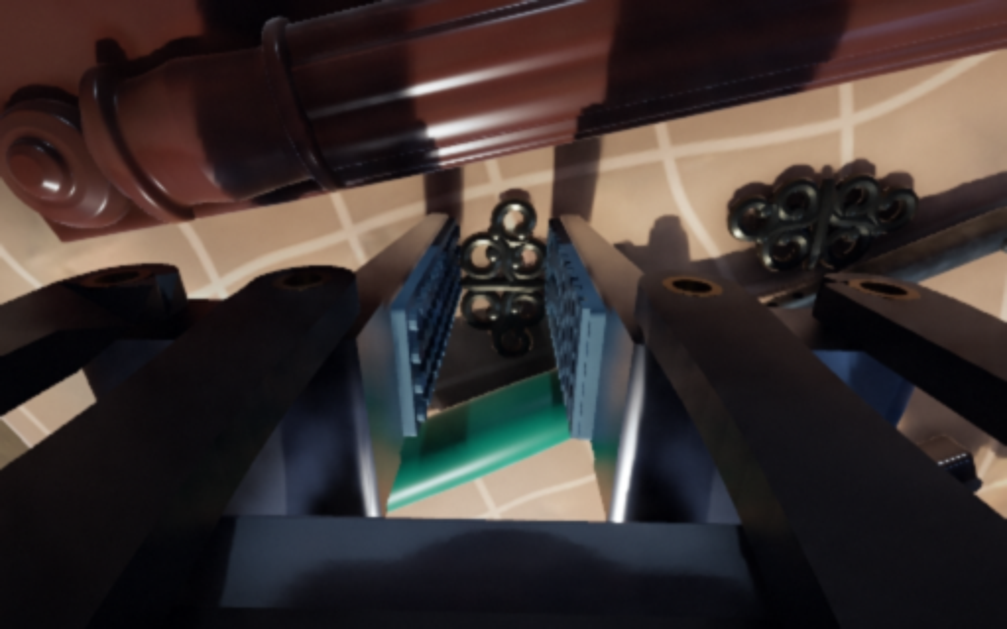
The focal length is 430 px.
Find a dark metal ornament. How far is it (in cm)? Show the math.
Pixel: (510, 315)
Edges: (502, 200), (502, 355)
Apparent span = 355 - 200 = 155 px
Physical span: about 4.3 cm
Depth = focal length * physical span / apparent span = 430 * 4.3 / 155 = 11.9 cm
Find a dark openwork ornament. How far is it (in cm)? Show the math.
Pixel: (777, 223)
Edges: (727, 228), (912, 217)
Apparent span = sqrt((912 - 727)^2 + (228 - 217)^2) = 185 px
Physical span: about 4.5 cm
Depth = focal length * physical span / apparent span = 430 * 4.5 / 185 = 10.5 cm
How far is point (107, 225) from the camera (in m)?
0.078
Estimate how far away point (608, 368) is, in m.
0.055
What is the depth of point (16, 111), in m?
0.068
